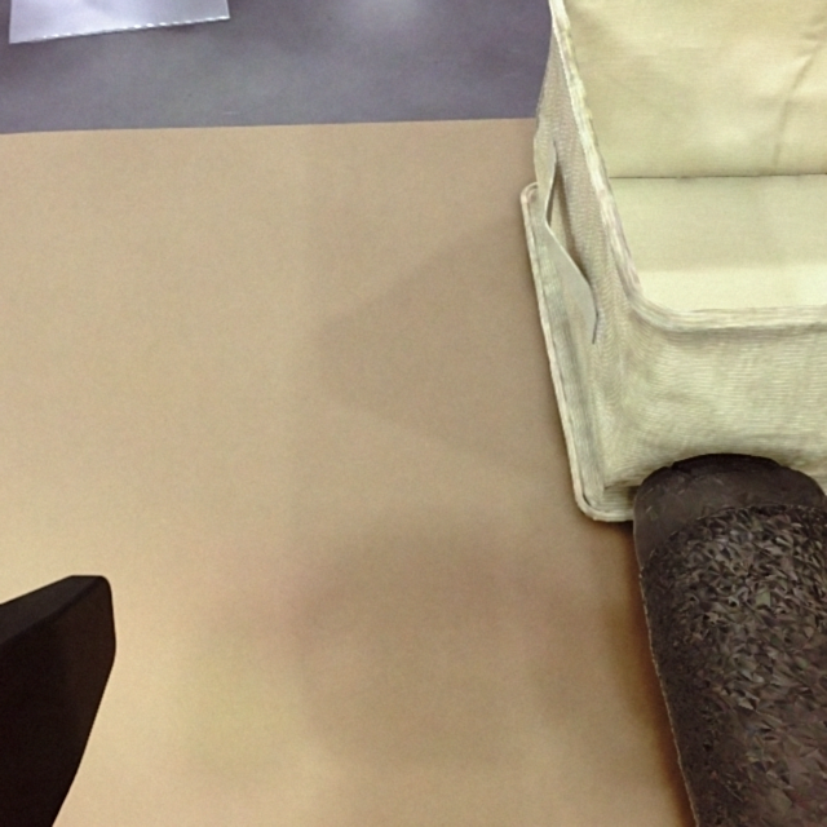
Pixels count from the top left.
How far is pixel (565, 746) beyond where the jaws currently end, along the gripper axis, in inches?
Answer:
9.2 inches.
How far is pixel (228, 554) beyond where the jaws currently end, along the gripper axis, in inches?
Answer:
11.7 inches.
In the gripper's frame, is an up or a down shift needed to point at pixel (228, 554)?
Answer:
Down.
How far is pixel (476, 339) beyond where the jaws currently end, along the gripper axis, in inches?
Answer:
15.6 inches.
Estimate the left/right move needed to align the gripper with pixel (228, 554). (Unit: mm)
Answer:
96 millimeters to the left.
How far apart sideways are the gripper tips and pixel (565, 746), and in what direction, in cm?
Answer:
4.9 centimeters to the right.
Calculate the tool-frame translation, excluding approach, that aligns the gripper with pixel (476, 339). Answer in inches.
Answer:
0.7 inches to the right; 2.0 inches down.
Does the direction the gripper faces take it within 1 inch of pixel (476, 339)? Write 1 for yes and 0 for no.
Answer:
0
